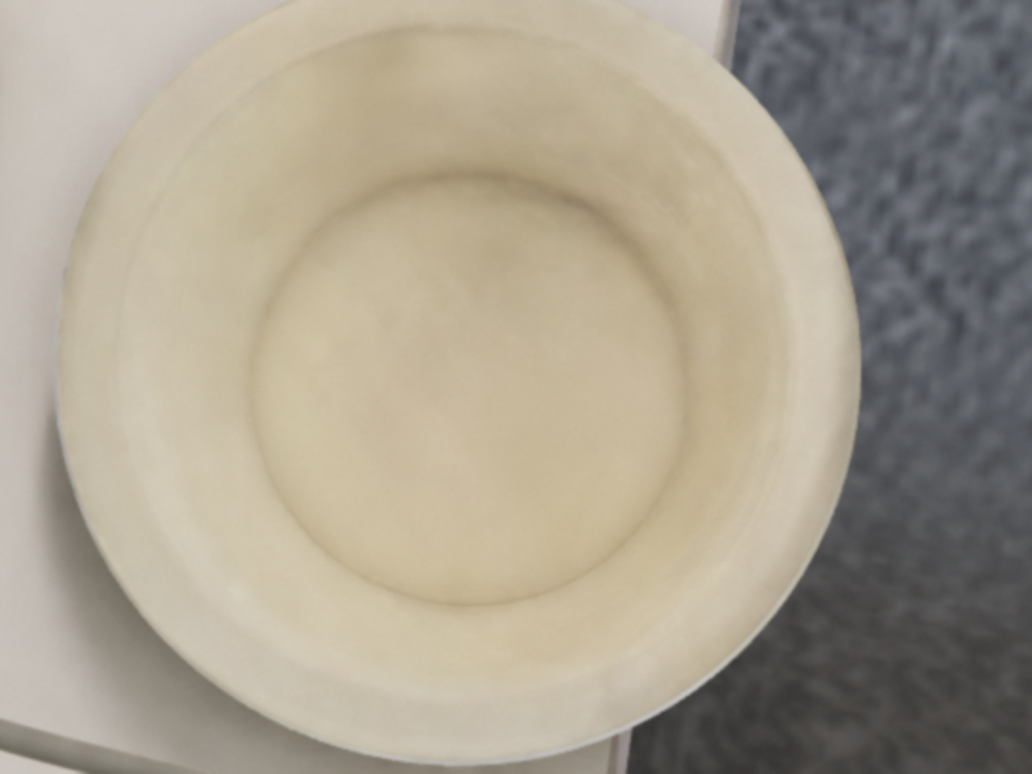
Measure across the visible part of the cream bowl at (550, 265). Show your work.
True span ≈ 16.0 cm
Edges: (53, 366), (860, 366)
Span in the image = 860 − 53 = 807 px
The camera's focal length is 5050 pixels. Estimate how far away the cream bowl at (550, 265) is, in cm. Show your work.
Distance = focal length × true span ÷ span in the image = 5050 × 16.0 ÷ 807 = 100.1 cm
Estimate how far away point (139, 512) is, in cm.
99.9
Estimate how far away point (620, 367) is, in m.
1.033
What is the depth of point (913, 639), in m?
1.754
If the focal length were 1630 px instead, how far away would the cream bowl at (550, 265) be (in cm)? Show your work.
Distance = focal length × true span ÷ span in the image = 1630 × 16.0 ÷ 807 = 32.3 cm
